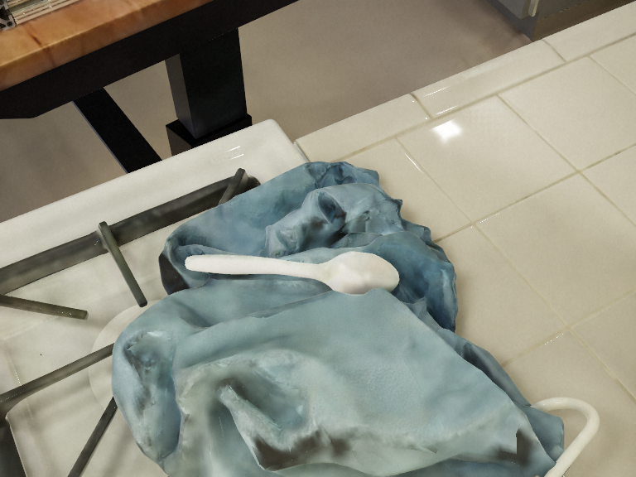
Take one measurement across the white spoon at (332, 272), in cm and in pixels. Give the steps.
Physical span ≈ 12.1 cm
Endpoints: (213, 272), (398, 272)
Apparent span = 398 - 213 = 185 px
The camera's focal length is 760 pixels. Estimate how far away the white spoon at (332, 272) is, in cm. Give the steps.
Depth = focal length × physical span / apparent span = 760 × 12.1 / 185 = 49.7 cm
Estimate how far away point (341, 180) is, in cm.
61.9
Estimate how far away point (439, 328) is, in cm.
48.6
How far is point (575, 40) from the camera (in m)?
0.745
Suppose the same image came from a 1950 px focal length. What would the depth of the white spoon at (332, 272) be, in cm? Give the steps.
Depth = focal length × physical span / apparent span = 1950 × 12.1 / 185 = 127.5 cm
